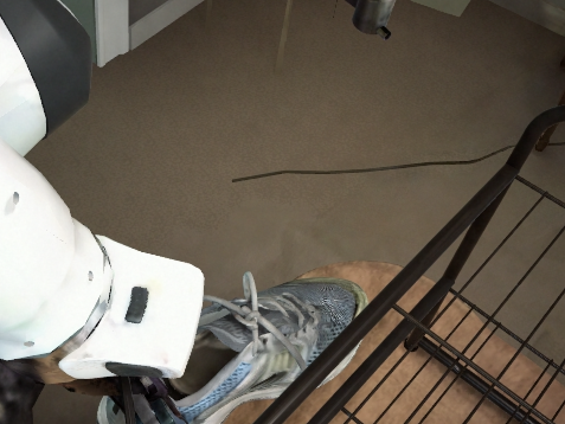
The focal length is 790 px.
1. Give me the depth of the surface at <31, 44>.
1.3 ft
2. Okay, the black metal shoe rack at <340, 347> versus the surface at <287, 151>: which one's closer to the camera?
The black metal shoe rack at <340, 347>
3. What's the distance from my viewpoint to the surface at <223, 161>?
7.0 ft
